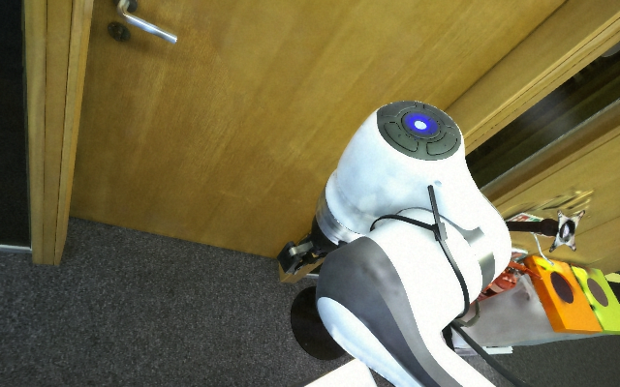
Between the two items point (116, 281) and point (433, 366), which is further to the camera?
point (116, 281)

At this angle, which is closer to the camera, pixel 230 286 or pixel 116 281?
pixel 116 281

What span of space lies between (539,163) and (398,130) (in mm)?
1131

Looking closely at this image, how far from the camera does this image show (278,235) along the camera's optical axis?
1671mm

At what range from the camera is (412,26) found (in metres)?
0.884

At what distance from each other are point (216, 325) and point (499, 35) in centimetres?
140.5

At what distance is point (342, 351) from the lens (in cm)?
177.2

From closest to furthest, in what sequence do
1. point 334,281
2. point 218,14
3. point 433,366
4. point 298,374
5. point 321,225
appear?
point 433,366
point 334,281
point 321,225
point 218,14
point 298,374

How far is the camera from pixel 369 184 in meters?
0.319

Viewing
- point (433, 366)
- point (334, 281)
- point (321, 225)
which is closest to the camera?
point (433, 366)

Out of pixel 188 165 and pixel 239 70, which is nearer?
pixel 239 70

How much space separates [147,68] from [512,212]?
4.344ft

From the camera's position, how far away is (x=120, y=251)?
150.9cm

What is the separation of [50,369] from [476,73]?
1.564m

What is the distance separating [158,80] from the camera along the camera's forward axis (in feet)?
3.212

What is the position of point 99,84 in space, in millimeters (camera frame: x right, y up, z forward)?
(-550, 284, 981)

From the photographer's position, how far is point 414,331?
254 millimetres

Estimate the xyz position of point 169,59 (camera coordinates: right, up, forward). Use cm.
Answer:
(-34.8, 33.1, 92.9)

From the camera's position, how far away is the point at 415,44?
0.922m

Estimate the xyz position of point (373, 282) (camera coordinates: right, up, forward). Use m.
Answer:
(0.044, -0.062, 0.259)

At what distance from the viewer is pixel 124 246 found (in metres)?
1.527

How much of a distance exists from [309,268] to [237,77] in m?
0.985

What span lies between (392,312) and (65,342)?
4.604ft
